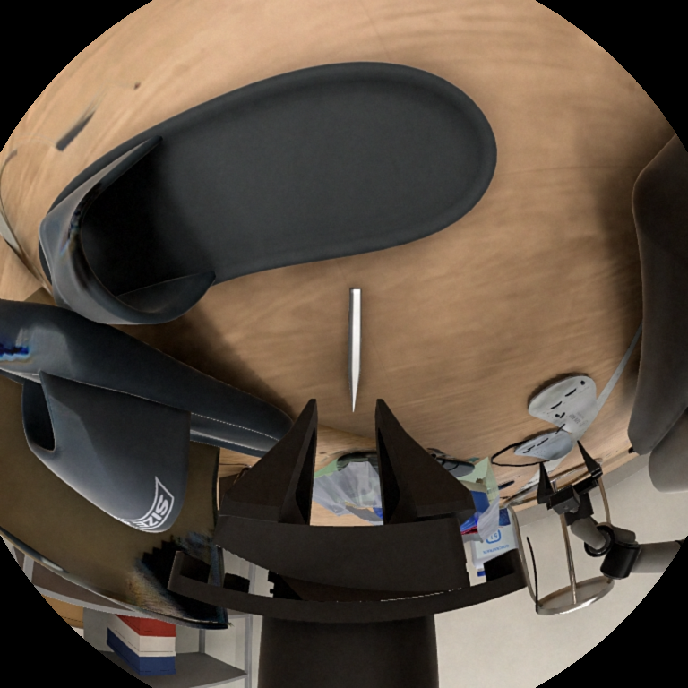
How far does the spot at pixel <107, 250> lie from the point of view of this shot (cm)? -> 10.2cm
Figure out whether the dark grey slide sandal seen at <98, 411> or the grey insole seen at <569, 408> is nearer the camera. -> The dark grey slide sandal
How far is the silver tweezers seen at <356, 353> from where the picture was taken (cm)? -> 17.6cm
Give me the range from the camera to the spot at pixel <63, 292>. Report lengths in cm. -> 6.3cm
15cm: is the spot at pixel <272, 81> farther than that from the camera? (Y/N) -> N
